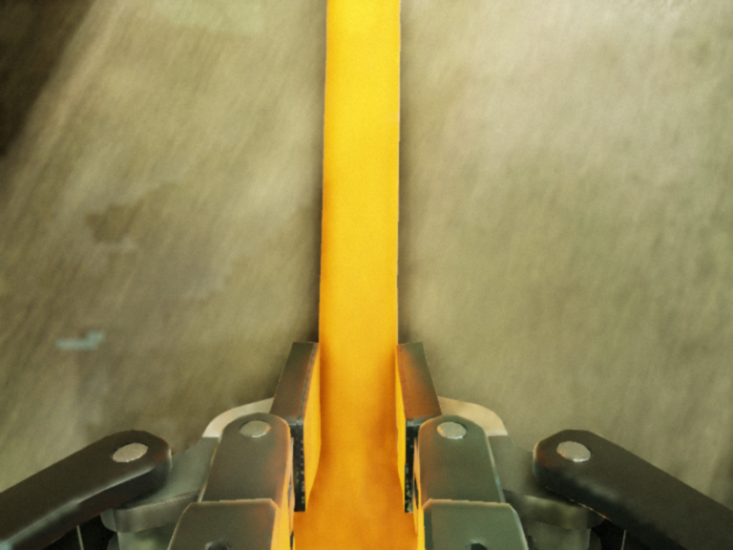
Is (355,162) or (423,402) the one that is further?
(355,162)

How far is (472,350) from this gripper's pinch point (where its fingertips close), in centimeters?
3.2

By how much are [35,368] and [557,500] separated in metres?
0.13

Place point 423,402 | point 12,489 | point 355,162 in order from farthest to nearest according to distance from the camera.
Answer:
1. point 355,162
2. point 423,402
3. point 12,489

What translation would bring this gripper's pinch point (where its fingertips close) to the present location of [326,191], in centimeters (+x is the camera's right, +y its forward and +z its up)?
(-0.8, 0.1, 4.9)

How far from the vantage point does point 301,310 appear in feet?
0.47

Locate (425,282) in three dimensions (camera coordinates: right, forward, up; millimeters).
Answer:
(16, 143, -2)

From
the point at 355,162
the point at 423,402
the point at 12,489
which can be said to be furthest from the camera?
the point at 355,162

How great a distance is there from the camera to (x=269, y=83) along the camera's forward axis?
150mm

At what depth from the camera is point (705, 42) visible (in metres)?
0.15

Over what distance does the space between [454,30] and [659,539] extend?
13.7 cm

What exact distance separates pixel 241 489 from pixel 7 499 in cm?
3.2

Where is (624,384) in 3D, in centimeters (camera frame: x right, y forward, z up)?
(7.0, 13.9, -2.9)

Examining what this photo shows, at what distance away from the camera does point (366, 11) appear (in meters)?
0.14

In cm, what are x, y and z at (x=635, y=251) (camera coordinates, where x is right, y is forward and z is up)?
(7.5, 14.4, 0.7)

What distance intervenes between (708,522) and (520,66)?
126 millimetres

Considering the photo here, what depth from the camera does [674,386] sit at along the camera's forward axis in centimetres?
13.9

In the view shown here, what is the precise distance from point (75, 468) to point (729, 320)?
158mm

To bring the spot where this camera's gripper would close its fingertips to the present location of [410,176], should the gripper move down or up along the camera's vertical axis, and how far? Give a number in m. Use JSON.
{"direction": "up", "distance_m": 0.055}

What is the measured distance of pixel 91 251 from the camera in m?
0.14

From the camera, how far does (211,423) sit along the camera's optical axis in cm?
10.0

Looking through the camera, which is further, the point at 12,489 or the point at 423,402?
the point at 423,402

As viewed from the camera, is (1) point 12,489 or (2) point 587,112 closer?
(1) point 12,489

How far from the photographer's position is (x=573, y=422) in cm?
13.8

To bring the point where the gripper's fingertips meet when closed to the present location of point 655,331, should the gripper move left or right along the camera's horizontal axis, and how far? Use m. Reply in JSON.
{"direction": "right", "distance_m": 0.081}

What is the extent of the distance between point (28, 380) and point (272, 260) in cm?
7.3

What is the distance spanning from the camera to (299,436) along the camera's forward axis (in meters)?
0.10
